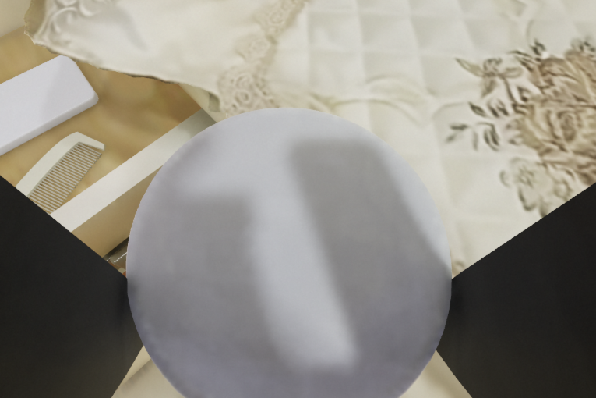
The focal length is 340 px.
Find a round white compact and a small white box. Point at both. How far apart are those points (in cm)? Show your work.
Round white compact: at (301, 254), depth ≈ 7.8 cm
Small white box: at (14, 123), depth ≈ 30.9 cm
Offset across the image ≈ 24.4 cm
Depth offset = 30.9 - 7.8 = 23.1 cm
Distance = √(offset across the image² + depth offset²) = √(24.4² + 23.1²) = 33.6 cm
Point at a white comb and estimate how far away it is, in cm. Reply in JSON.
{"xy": [30, 186], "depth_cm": 28.7}
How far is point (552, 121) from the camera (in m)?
0.166
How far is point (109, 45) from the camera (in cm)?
19.2
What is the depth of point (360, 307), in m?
0.073
